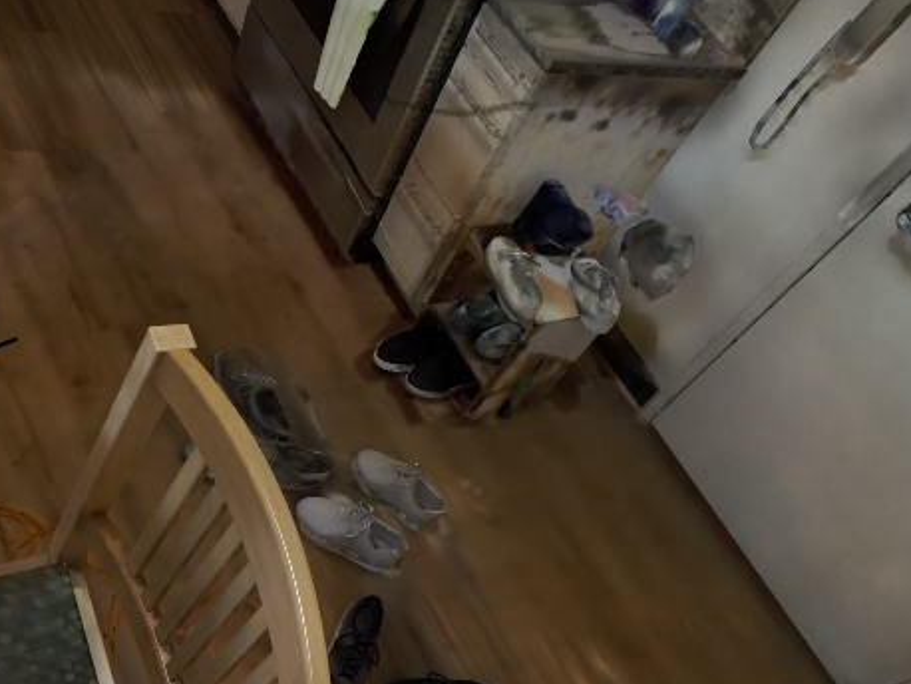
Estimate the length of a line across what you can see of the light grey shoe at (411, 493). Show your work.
Actual size ≈ 24.1 cm
Opposite edges: (360, 452), (441, 518)
Size in the image = √((441 - 360)² + (518 - 452)²) = 104 px
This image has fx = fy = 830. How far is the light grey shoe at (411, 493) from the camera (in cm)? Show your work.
Distance from the camera = focal length × actual size / size in the image = 830 × 24.1 / 104 = 192.3 cm
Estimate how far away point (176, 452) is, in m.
1.76
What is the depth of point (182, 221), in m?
2.12
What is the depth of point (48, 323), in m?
1.80
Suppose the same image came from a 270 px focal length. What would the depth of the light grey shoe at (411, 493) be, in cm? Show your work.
Distance from the camera = focal length × actual size / size in the image = 270 × 24.1 / 104 = 62.6 cm
